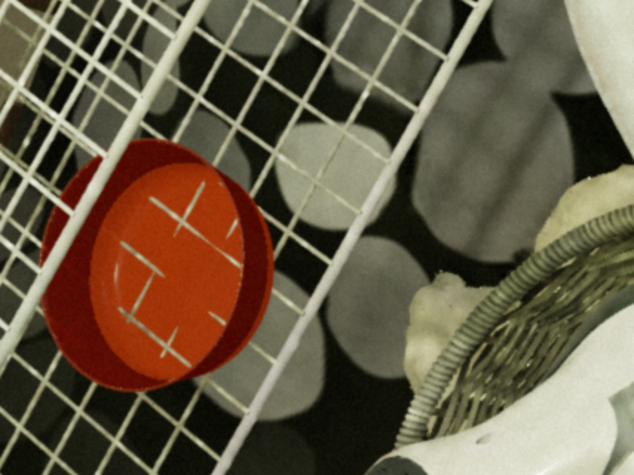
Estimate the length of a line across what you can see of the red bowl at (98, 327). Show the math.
Real span ≈ 11.7 cm
Opposite edges: (106, 387), (227, 176)
Span in the image = √((227 - 106)² + (387 - 176)²) = 243 px
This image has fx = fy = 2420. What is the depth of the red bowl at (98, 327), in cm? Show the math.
Distance = focal length · real span / span in the image = 2420 · 11.7 / 243 = 116.5 cm
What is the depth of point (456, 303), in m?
1.189
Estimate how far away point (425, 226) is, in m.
1.245
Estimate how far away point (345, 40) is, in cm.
128.8
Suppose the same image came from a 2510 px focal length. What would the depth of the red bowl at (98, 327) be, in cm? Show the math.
Distance = focal length · real span / span in the image = 2510 · 11.7 / 243 = 120.9 cm
